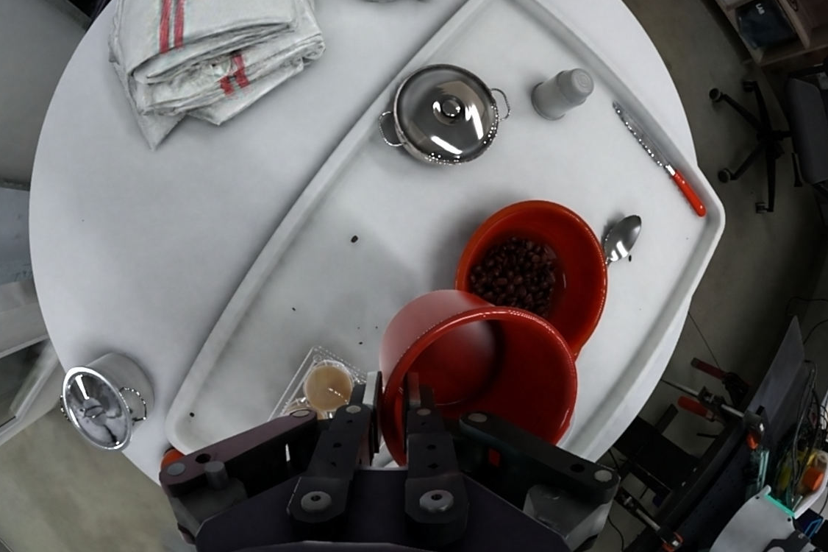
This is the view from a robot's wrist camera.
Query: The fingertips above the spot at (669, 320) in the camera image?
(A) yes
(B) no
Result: (B)
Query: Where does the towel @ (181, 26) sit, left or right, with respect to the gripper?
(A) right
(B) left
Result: (B)
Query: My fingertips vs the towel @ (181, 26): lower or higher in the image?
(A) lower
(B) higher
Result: (A)
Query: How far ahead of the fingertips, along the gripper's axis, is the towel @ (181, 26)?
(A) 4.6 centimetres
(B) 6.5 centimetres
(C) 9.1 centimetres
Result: (C)
